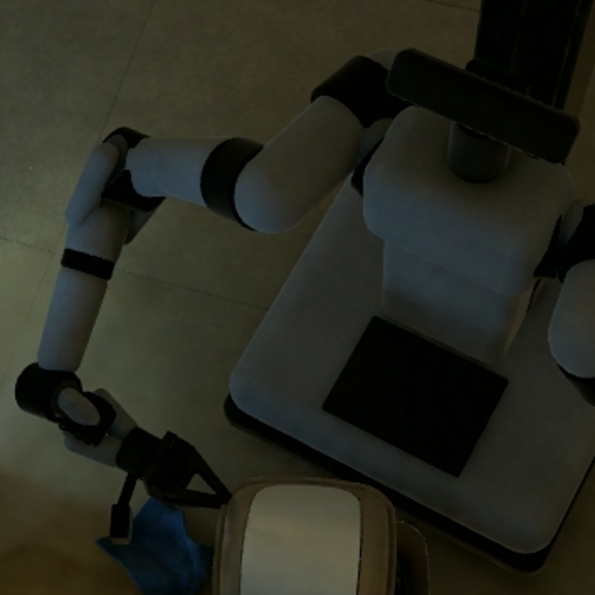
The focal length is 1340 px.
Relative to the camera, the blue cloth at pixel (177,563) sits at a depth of 1.85 m.
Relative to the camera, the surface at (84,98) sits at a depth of 2.19 m.
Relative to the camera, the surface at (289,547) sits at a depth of 1.50 m.
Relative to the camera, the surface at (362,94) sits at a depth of 1.39 m.
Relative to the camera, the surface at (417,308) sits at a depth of 1.64 m.
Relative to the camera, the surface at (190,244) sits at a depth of 2.08 m.
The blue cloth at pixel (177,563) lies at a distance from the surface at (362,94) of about 0.77 m.
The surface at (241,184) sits 1.36 m from the camera.
